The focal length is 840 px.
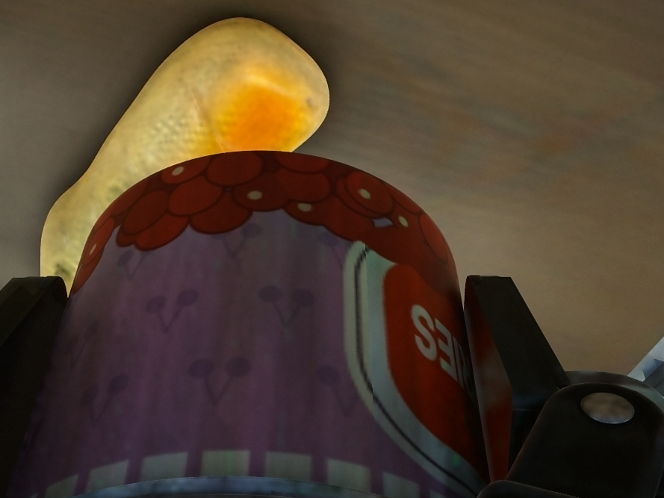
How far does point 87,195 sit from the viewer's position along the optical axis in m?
0.20

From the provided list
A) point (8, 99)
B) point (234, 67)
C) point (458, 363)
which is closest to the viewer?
point (458, 363)

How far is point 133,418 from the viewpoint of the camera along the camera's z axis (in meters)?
0.09

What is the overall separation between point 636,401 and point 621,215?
0.15 m

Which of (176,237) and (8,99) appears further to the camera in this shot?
(8,99)

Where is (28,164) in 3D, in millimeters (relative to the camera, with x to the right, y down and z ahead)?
(-77, -21, 214)

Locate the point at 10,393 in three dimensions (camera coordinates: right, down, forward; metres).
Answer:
(-0.041, 0.018, 0.108)

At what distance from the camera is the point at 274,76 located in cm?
17.6

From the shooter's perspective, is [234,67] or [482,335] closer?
[482,335]

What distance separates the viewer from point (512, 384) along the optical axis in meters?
0.10

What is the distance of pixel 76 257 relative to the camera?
0.679ft

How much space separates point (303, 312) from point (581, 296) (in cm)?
16.5

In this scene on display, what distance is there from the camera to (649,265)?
0.775ft

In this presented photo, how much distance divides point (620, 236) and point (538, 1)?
0.08 meters

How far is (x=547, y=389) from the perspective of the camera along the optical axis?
94mm

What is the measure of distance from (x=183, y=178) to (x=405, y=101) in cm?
9.4

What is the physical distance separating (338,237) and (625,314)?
0.17 meters

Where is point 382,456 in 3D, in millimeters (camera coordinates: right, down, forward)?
(5, 22, 89)

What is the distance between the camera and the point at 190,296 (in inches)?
3.96

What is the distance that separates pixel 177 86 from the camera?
7.09 inches

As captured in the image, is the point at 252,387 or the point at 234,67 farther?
the point at 234,67

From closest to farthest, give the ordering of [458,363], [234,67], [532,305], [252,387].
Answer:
[252,387]
[458,363]
[234,67]
[532,305]
